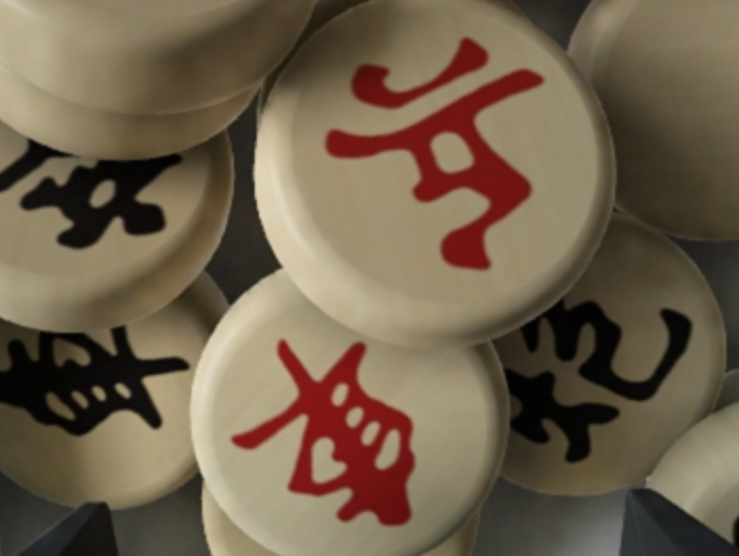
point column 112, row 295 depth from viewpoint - 12.7 centimeters
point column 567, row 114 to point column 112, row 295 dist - 6.4 centimeters
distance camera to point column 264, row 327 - 13.1 centimeters
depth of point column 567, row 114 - 12.2 centimeters
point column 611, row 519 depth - 17.2 centimeters
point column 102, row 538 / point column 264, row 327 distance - 3.5 centimeters
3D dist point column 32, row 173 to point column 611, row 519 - 11.4 centimeters
